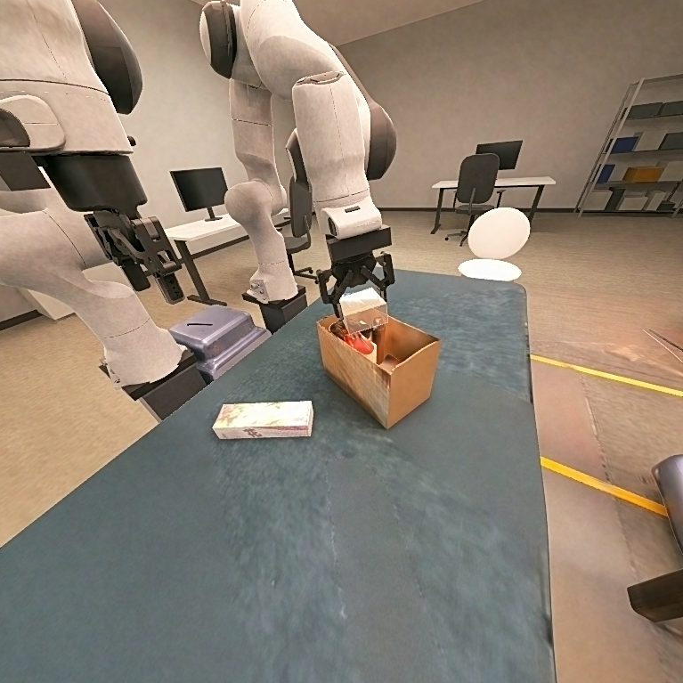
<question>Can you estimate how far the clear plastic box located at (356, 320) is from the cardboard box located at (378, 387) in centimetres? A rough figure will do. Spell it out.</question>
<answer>Thirteen centimetres.</answer>
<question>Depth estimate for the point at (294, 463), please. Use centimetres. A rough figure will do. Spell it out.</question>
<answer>Forty-five centimetres.</answer>
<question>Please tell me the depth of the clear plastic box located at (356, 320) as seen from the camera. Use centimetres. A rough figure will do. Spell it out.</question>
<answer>Forty-six centimetres.</answer>
